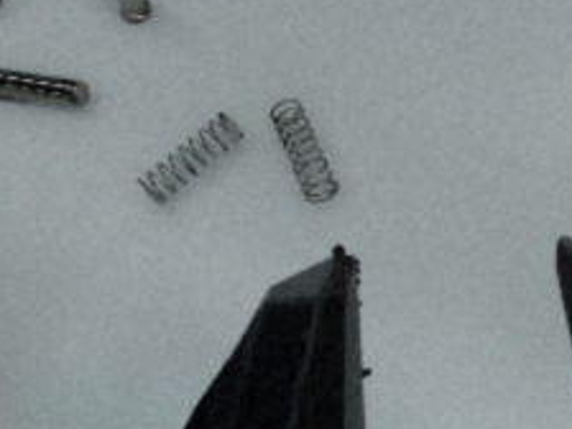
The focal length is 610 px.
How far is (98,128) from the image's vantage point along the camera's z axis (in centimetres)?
32.6

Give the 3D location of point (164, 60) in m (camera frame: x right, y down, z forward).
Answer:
(-0.060, -0.079, 0.337)

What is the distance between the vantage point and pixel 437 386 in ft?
0.782

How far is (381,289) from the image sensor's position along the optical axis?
260mm

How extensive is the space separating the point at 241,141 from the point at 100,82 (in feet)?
0.276

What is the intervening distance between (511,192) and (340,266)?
0.194 meters

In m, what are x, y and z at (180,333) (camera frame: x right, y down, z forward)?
(-0.043, 0.050, 0.271)

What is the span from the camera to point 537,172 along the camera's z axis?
0.880 ft

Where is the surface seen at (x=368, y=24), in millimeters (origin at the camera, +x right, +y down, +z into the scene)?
(45, -100, 323)

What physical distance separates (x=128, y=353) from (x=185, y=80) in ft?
0.457

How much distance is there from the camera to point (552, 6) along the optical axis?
1.004 ft

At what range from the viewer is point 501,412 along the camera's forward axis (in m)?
0.229

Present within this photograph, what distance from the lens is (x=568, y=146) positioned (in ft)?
0.888

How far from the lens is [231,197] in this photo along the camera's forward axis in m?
0.294

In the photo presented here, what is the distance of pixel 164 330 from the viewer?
0.896ft

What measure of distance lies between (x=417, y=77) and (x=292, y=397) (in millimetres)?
263
